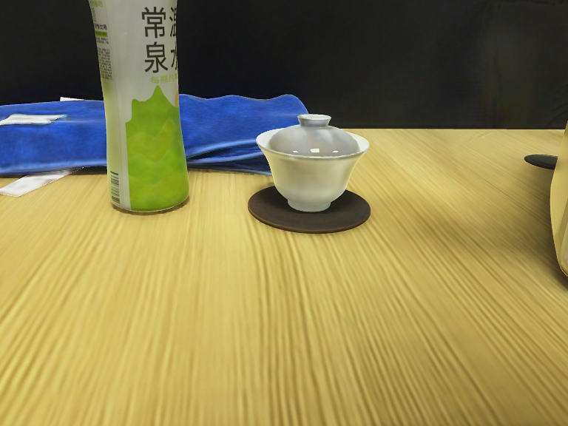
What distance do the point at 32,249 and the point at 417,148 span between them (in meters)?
0.428

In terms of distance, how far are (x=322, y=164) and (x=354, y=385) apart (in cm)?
16.9

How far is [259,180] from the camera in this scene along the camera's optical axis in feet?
1.495

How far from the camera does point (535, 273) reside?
0.312 metres

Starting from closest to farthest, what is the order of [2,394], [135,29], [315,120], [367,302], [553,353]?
[2,394], [553,353], [367,302], [135,29], [315,120]

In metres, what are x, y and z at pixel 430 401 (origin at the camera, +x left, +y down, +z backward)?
(-0.063, 0.081, -0.208)

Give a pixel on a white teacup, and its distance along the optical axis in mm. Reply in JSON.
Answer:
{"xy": [302, 177], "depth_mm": 354}

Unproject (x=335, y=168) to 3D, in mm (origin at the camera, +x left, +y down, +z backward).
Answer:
(-37, -32, -349)

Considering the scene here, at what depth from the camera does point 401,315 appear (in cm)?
26.5

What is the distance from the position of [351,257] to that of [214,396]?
148mm

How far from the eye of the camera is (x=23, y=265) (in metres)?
0.300

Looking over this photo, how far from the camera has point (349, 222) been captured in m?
0.365

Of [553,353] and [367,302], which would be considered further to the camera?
[367,302]

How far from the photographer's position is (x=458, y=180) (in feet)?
1.562

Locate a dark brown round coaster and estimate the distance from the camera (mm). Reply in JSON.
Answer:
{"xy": [264, 209], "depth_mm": 383}

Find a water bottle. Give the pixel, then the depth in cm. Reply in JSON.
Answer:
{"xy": [131, 129], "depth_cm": 35.0}

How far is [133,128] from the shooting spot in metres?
0.349

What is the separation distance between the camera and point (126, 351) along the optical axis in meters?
0.231

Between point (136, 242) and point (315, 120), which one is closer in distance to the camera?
point (136, 242)

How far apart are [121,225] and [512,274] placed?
0.895 feet
